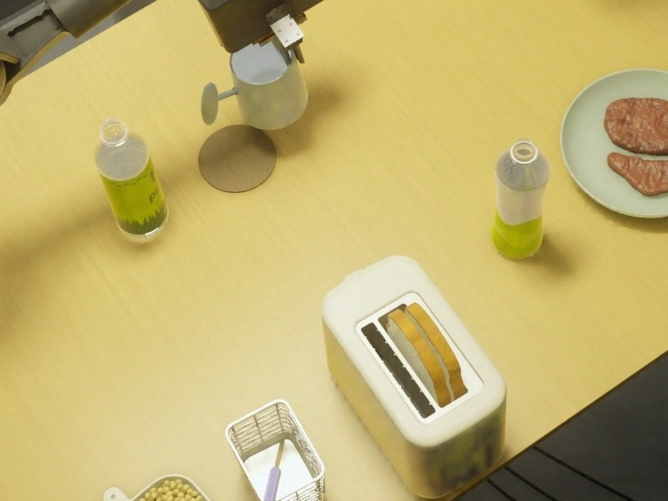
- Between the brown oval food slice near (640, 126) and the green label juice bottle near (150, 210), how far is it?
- Best guess: 0.63 m.
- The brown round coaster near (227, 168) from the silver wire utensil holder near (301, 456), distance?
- I'd say 0.41 m.
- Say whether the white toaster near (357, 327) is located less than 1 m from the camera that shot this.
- no
